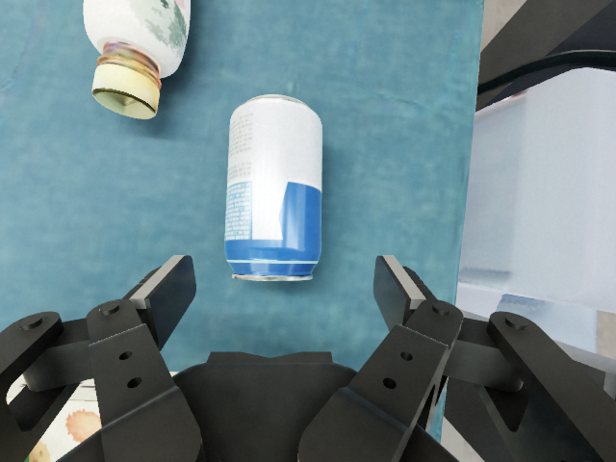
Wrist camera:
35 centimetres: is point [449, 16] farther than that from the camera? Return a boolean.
False

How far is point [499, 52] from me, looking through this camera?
Close to 47.9 centimetres.

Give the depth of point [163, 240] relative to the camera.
Roughly 21.6 centimetres from the viewpoint.

